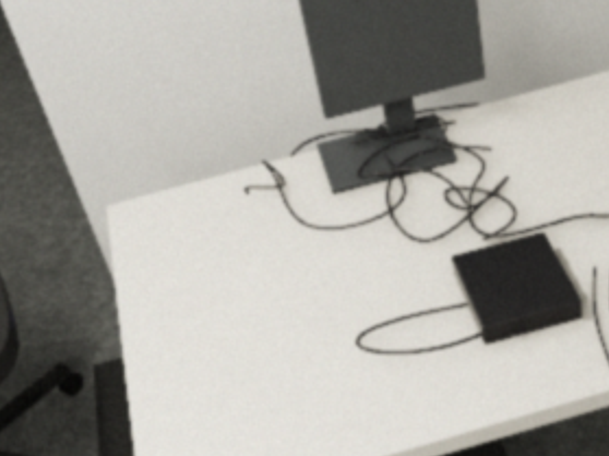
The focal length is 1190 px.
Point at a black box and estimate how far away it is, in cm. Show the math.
Position in the image: (498, 304)
Endpoints: (467, 301), (567, 273)
Apparent size = √((567 − 467)² + (301 − 273)²) = 104 px
Actual size ≈ 14.4 cm
Distance from the camera = focal length × actual size ÷ apparent size = 1190 × 14.4 ÷ 104 = 164.8 cm
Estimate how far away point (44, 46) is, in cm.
232.9
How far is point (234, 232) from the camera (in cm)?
187.6
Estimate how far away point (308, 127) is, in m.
2.58
